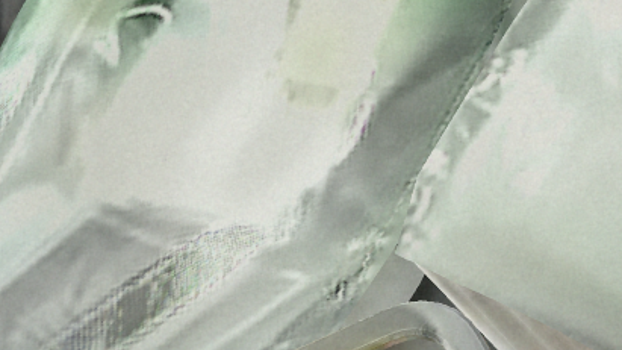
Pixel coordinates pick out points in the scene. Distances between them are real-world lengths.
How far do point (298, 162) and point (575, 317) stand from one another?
82 millimetres

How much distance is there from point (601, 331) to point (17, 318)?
0.125m

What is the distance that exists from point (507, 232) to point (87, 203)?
0.330ft

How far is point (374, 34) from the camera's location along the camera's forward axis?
0.502 m

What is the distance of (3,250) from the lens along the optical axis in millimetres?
518

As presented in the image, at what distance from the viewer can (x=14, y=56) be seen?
1.750ft

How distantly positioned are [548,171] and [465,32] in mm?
63

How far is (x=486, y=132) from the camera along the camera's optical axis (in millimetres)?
450

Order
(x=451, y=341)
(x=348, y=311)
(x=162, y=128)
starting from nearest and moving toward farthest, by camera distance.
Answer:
(x=451, y=341) → (x=348, y=311) → (x=162, y=128)

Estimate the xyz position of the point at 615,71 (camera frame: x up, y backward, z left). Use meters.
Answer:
(0.016, -0.446, -0.047)

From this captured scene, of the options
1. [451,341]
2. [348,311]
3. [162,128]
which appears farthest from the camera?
[162,128]

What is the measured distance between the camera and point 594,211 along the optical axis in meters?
0.435

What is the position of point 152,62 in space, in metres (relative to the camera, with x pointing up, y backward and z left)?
(0.020, -0.514, 0.028)

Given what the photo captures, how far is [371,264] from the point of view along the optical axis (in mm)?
481

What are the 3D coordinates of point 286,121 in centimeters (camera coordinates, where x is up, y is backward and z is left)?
(0.9, -50.2, 0.4)

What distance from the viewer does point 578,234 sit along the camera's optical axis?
435 mm

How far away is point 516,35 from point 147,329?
8.5 cm

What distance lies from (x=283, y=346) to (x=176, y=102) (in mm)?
55

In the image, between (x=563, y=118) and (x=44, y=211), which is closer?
(x=563, y=118)

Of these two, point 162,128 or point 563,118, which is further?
point 162,128

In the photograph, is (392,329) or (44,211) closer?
(392,329)

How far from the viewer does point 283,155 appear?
0.500m

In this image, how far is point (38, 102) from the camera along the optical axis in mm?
522
